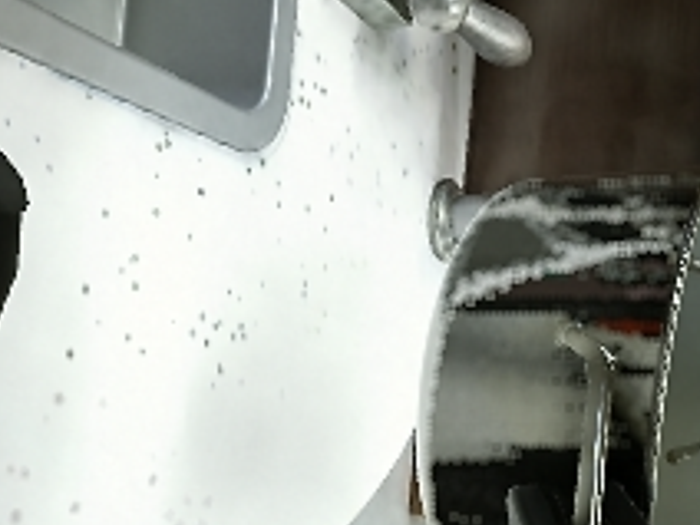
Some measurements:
For the spot at 203,374 versus the spot at 691,94, closer to the camera is the spot at 203,374.
The real-world distance between the spot at 127,470 and the spot at 160,460 is approximately 1.5 centimeters.
From the viewpoint of this photo, the spot at 77,222 is 25.0 centimeters away.
From the lens, the spot at 447,282 is about 19.9 centimeters away.
Between the spot at 691,94 and the spot at 203,374, the distance is 28.6 centimeters.
Relative to the camera, the spot at 160,460 sits at a depth of 27.7 centimeters.
In the real scene, the spot at 520,4 and the spot at 447,282 are separated by 32.8 centimeters, point to point.
